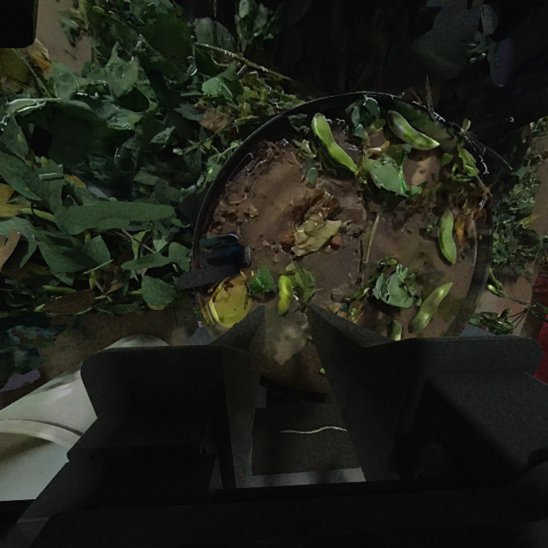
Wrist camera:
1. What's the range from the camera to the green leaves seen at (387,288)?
6.0 in
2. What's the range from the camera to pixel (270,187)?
5.5 in
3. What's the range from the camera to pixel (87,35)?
14.0 in
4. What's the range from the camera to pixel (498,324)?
19.5 in
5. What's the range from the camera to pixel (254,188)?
5.5 in
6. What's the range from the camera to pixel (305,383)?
7.0 in
